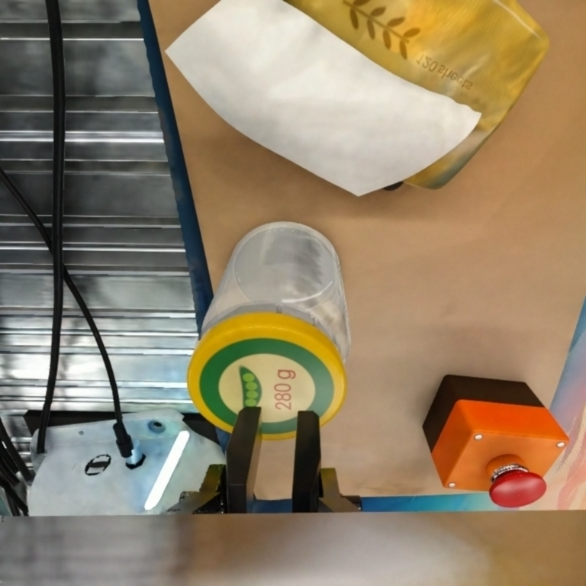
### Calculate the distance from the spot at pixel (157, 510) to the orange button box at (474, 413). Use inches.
It's about 10.5 in.

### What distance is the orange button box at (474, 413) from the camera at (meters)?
Somewhere near 0.291 m.

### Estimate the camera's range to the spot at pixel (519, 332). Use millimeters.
Close to 308 mm.

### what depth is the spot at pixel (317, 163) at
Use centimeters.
Close to 20.5 cm.

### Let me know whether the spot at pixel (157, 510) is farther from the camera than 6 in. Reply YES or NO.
YES

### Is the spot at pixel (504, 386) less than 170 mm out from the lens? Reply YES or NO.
NO

